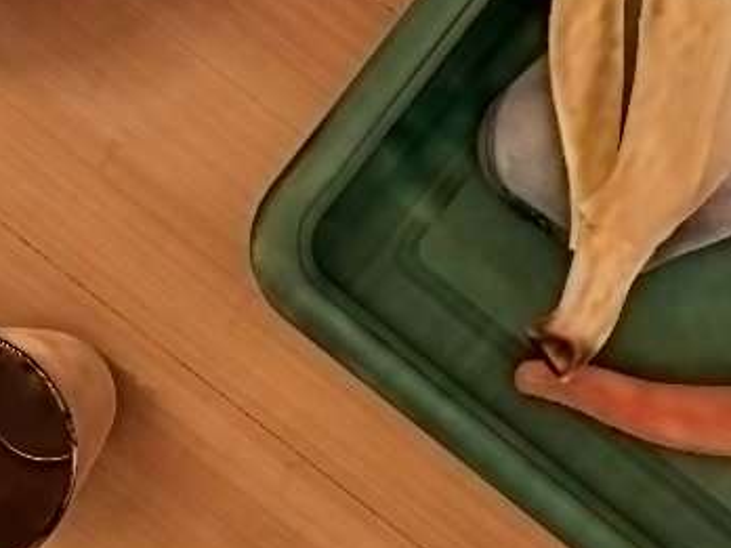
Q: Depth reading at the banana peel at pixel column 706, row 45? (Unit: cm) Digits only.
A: 23.6
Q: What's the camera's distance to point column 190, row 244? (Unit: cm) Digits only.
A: 27.5
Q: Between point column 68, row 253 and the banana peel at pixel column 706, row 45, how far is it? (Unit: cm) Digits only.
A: 22.4
